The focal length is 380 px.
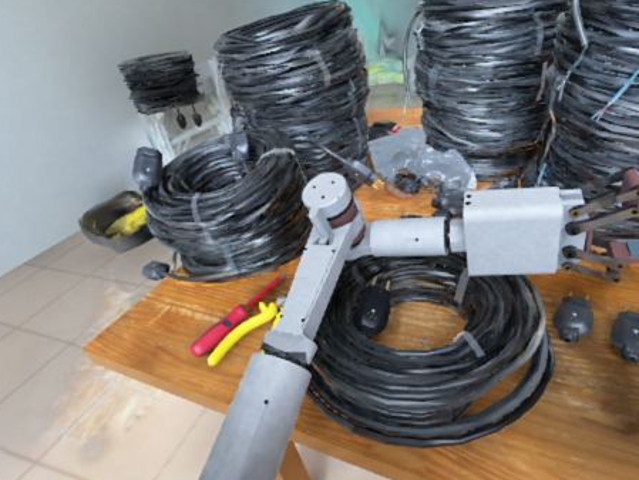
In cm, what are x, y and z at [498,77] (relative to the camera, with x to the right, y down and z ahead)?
(32.1, -28.9, 65.8)

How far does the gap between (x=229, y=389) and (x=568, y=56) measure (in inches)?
25.67

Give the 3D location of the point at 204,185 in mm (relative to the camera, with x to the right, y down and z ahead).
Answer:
(-224, -106, 776)

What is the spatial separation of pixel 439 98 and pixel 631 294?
0.476m

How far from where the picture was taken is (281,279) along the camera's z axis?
26.20 inches

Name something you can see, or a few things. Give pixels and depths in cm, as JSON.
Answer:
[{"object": "yellow-handled side cutters", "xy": [272, 312], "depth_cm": 57.8}, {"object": "red screwdriver", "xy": [197, 349], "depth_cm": 53.4}]

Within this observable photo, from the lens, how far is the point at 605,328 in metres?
0.446

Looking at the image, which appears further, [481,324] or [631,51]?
[631,51]

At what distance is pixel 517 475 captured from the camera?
336 mm

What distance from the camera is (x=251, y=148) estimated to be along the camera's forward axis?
738 mm

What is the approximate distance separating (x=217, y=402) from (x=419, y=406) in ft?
0.906

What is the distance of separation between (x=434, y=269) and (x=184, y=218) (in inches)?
15.14

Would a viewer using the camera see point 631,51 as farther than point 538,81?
No

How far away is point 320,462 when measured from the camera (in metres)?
1.146

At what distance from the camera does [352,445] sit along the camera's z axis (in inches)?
15.60

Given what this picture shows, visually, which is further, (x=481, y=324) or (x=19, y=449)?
(x=19, y=449)

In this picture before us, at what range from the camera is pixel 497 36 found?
2.054 ft

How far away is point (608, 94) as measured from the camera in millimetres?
463
